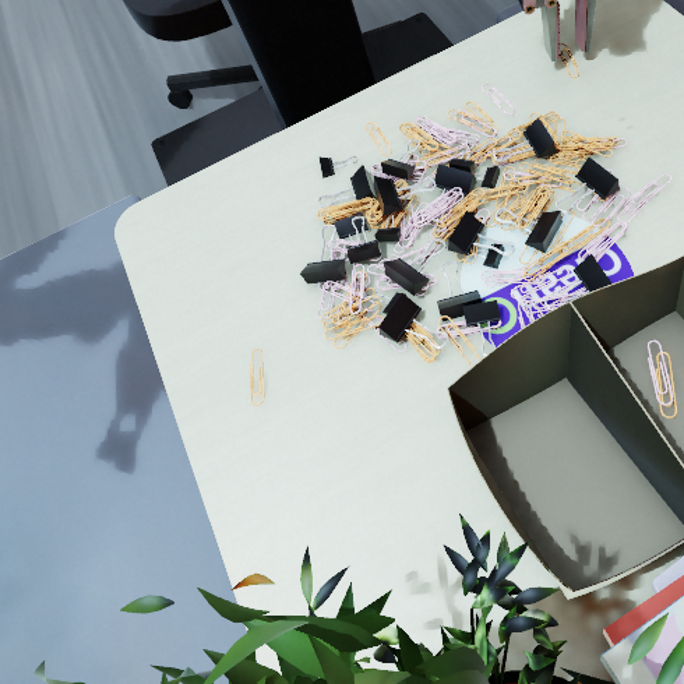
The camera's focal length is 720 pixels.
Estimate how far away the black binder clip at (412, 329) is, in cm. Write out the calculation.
Physical size ≈ 4.5 cm
Edge pixels: (389, 312), (438, 348)
Size in the image = √((438 − 389)² + (348 − 312)²) = 61 px
Depth = focal length × physical size ÷ size in the image = 720 × 4.5 ÷ 61 = 53.1 cm
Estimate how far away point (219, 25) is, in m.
1.27
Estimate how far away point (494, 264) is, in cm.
54.2
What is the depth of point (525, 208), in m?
0.57
